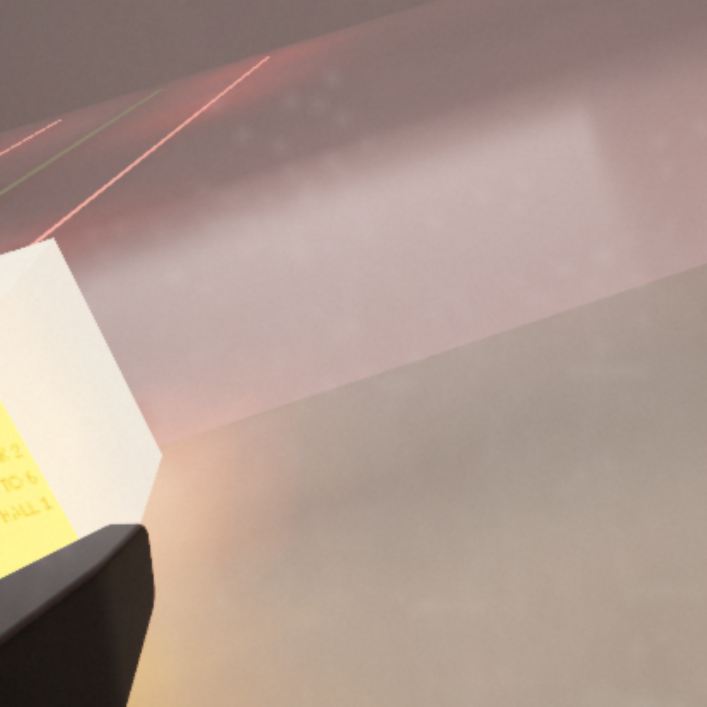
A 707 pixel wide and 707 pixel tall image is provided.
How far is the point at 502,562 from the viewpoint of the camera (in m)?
1.638

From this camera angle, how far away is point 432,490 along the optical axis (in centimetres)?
190.4

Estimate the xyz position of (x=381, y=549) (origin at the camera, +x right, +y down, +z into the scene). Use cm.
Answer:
(5.6, 36.7, 179.5)

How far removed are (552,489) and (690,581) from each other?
1.227 feet

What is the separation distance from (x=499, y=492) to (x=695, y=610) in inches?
19.81

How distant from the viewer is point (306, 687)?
154.5cm

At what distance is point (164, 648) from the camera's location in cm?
176.4

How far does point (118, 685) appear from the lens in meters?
0.101

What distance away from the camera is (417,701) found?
4.704 feet

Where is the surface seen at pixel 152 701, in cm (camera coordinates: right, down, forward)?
(-33.1, 58.1, 165.0)

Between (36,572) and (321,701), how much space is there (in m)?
1.504

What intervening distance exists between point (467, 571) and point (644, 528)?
12.39 inches

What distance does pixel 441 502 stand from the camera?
185.8cm

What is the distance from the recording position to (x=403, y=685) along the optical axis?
1.471 meters

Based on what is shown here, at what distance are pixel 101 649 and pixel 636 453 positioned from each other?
177.9cm

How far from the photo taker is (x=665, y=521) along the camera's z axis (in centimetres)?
158.0

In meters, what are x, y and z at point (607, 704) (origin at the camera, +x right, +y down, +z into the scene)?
(0.352, 0.486, 1.301)
